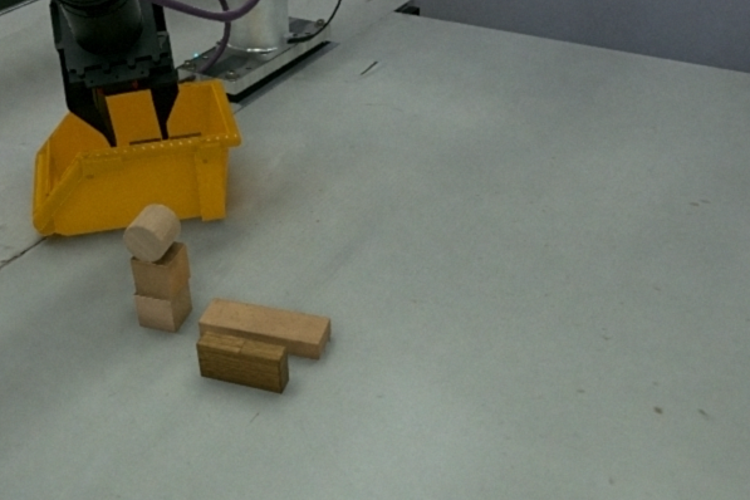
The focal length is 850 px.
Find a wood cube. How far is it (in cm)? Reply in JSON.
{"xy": [147, 307], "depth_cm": 61.2}
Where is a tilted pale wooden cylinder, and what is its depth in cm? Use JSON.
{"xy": [158, 233], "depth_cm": 57.5}
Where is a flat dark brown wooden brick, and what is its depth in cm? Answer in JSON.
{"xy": [212, 353], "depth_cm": 56.5}
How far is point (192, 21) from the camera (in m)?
1.14
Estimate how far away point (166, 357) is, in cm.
60.0
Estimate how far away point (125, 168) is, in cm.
70.3
